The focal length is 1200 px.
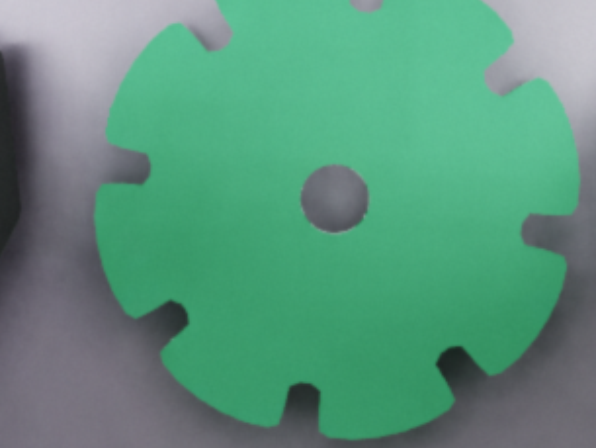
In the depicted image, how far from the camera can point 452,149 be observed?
83 millimetres

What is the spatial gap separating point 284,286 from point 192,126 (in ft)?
0.042

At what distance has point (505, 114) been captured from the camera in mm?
83

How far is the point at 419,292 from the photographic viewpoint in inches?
3.28

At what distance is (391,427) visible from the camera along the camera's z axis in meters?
0.084

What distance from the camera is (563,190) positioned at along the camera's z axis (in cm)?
8.3

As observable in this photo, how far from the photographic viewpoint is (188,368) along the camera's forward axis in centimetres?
8.4

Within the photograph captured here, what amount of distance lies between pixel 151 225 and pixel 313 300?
1.2 cm

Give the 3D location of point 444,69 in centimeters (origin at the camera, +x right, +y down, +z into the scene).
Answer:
(1.0, -1.1, 8.3)

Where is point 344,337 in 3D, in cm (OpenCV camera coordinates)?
(0.3, 0.8, 8.3)

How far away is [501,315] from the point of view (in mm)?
83

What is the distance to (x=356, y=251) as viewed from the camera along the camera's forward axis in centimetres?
8.3

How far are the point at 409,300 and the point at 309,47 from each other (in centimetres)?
1.9
